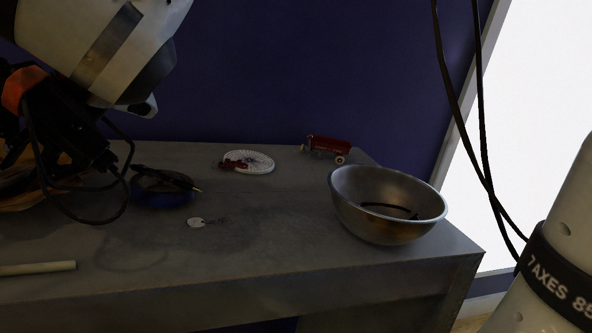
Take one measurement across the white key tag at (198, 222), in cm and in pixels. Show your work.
Physical span: about 4.3 cm
Edges: (185, 222), (214, 222)
Apparent span = 214 - 185 = 29 px
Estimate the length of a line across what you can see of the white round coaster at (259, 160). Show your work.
Physical span: about 10.2 cm
Edges: (223, 157), (274, 166)
Apparent span = sqrt((274 - 223)^2 + (166 - 157)^2) = 52 px
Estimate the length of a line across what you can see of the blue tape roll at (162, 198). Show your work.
Physical span: about 8.9 cm
Edges: (129, 184), (186, 204)
Apparent span = sqrt((186 - 129)^2 + (204 - 184)^2) = 60 px
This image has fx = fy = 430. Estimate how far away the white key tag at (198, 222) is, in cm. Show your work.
Depth = focal length * physical span / apparent span = 430 * 4.3 / 29 = 63.8 cm
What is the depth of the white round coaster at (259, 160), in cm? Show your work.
Depth = focal length * physical span / apparent span = 430 * 10.2 / 52 = 84.3 cm
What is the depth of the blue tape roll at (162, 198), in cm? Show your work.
Depth = focal length * physical span / apparent span = 430 * 8.9 / 60 = 63.8 cm
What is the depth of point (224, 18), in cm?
85.2
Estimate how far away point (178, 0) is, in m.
0.457
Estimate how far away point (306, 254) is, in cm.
62.8
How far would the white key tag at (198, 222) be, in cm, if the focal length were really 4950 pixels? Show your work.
Depth = focal length * physical span / apparent span = 4950 * 4.3 / 29 = 734.0 cm
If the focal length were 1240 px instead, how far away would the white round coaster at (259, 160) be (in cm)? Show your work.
Depth = focal length * physical span / apparent span = 1240 * 10.2 / 52 = 243.2 cm
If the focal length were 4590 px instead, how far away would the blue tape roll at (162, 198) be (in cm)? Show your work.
Depth = focal length * physical span / apparent span = 4590 * 8.9 / 60 = 680.9 cm
